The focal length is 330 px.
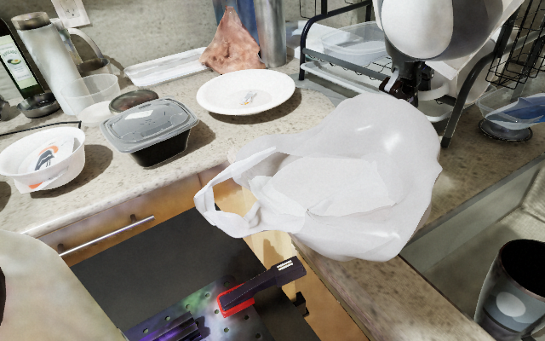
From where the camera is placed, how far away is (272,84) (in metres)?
0.80

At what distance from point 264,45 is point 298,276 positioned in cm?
69.5

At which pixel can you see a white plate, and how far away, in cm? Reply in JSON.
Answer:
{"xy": [272, 85], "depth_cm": 79.7}

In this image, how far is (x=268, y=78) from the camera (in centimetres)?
80.9

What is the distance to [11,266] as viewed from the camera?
99mm

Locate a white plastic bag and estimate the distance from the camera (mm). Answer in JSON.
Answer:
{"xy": [332, 171], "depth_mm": 554}

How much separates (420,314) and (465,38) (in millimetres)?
282

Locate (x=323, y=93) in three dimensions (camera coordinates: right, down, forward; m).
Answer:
(0.121, -0.184, 0.776)

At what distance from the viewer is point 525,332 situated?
0.41m

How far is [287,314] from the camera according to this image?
0.38 meters

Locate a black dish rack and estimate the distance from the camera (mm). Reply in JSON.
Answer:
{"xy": [496, 101], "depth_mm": 571}

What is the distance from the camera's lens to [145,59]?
104.7 cm

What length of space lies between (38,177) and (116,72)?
0.59m

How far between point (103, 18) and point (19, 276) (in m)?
1.05

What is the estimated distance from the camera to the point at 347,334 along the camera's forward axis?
50.4 cm

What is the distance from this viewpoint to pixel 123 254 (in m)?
0.47

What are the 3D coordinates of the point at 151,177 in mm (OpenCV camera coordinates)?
(-220, 13, 590)

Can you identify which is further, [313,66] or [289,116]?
[313,66]

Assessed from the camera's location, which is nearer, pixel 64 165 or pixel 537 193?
pixel 64 165

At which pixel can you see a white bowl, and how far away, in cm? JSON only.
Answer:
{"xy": [14, 150], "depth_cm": 59.2}

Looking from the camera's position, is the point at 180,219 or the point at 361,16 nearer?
the point at 180,219
